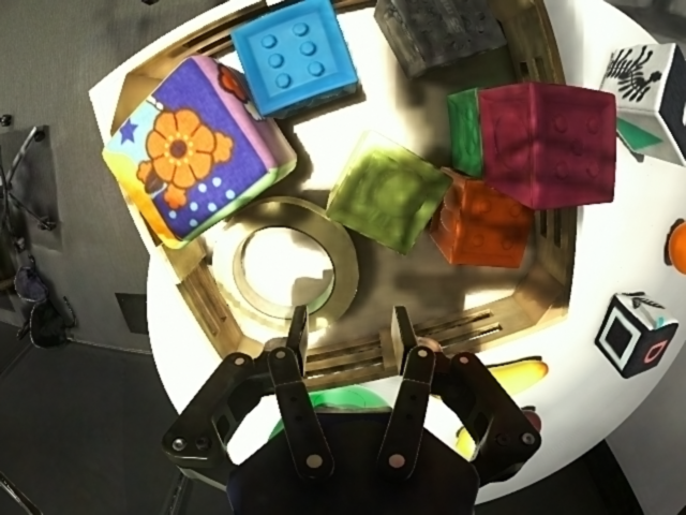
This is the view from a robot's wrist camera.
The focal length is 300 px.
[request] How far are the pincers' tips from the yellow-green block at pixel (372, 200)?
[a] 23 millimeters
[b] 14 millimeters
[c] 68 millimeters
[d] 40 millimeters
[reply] c
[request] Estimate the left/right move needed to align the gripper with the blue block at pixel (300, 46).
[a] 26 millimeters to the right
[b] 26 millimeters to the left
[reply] b
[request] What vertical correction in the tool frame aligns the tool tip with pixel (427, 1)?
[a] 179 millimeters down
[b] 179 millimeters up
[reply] b
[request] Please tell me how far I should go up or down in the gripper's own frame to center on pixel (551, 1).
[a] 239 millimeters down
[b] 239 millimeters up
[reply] b
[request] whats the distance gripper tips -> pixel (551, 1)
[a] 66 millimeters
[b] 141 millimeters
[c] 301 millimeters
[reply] c
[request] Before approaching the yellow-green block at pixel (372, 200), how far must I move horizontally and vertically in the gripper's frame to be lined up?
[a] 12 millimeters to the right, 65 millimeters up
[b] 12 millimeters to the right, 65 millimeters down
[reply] a
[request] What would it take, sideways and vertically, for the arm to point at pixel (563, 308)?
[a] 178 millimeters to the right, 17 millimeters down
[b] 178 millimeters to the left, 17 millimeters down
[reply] a
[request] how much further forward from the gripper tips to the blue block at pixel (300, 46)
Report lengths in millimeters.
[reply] 18 millimeters
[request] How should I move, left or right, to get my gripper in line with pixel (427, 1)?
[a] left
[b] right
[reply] b
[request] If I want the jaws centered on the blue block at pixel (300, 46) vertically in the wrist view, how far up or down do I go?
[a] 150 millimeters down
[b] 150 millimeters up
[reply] b
